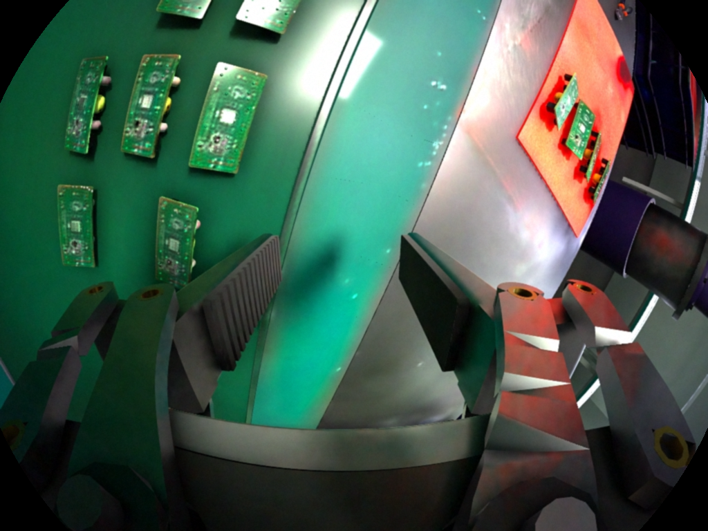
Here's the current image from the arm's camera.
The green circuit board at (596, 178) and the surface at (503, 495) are 36.6 cm apart.
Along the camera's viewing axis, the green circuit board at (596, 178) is 21.5 cm out.
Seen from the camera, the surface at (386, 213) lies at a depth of 17.8 cm.
